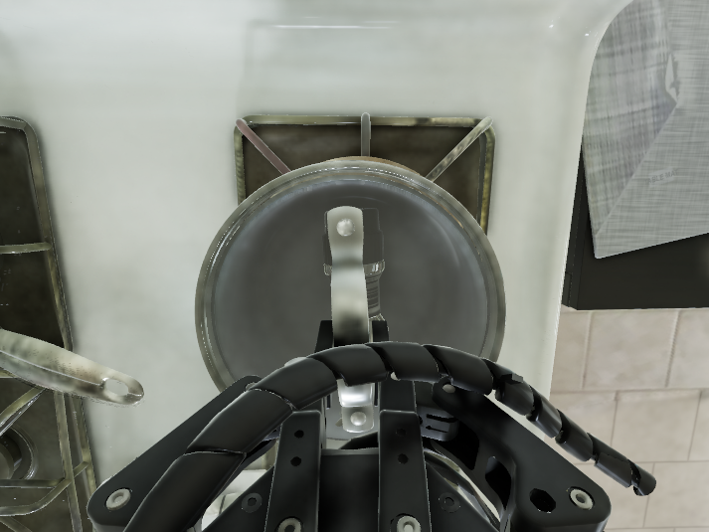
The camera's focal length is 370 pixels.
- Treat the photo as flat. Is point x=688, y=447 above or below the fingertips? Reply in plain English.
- In the photo, point x=688, y=447 is below the fingertips.
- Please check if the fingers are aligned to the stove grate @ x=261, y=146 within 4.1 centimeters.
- No
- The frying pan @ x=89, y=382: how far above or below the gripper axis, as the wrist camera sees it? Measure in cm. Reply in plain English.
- Go 6.1 centimeters down.
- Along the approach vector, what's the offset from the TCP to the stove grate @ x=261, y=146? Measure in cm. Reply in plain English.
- Something like 15.3 centimeters.
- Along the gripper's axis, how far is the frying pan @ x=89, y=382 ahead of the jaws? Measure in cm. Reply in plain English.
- About 3.8 centimeters along the axis.
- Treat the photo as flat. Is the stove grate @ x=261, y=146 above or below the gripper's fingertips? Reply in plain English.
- The stove grate @ x=261, y=146 appears above the gripper's fingertips in the photo.
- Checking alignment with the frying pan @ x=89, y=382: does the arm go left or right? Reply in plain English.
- Left, judging by the image.
